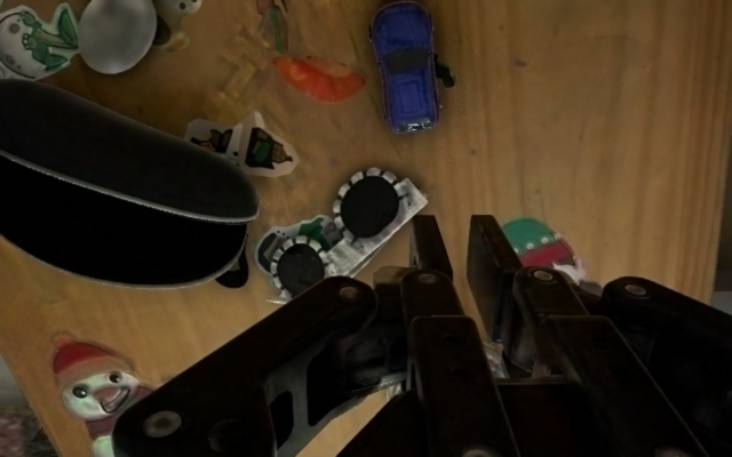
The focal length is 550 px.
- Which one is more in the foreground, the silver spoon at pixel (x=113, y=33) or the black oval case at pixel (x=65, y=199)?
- The silver spoon.
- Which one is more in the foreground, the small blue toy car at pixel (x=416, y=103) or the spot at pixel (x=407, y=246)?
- The small blue toy car at pixel (x=416, y=103).
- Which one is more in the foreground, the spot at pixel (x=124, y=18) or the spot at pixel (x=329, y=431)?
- The spot at pixel (x=124, y=18).
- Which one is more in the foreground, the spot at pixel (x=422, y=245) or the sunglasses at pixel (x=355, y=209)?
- The spot at pixel (x=422, y=245).
